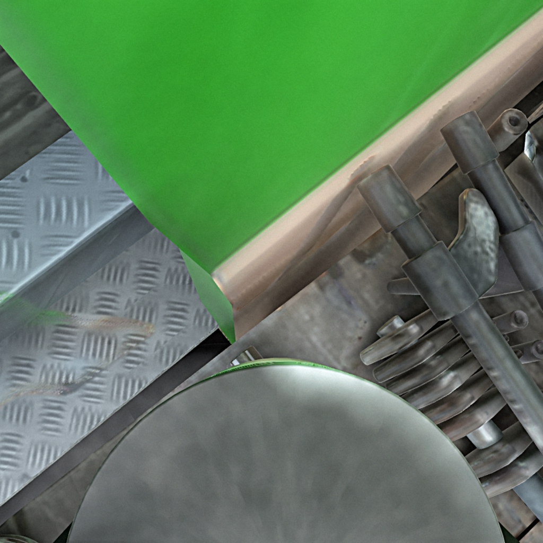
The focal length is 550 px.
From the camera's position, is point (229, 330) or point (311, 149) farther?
point (229, 330)

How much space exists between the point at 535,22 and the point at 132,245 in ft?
1.43

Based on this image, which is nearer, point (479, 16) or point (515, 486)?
point (479, 16)

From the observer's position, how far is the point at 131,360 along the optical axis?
55.4 cm

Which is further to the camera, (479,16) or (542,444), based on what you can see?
(542,444)

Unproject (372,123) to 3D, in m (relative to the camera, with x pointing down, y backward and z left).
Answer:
(-0.050, -0.185, -0.034)

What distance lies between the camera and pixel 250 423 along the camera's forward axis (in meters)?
0.10

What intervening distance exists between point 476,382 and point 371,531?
169mm

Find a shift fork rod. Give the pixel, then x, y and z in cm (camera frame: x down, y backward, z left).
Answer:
(457, 278), at (0.3, -21.7, -7.3)

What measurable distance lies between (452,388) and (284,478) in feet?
0.55

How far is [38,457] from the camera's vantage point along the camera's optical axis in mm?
539

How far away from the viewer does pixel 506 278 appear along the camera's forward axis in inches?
9.81

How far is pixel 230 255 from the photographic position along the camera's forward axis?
199 millimetres

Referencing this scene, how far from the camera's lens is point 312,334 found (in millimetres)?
273

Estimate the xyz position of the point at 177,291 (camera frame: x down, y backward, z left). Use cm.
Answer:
(2.0, -56.5, 9.6)

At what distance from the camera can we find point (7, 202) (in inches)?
15.30

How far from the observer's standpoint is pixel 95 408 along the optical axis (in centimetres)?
54.6
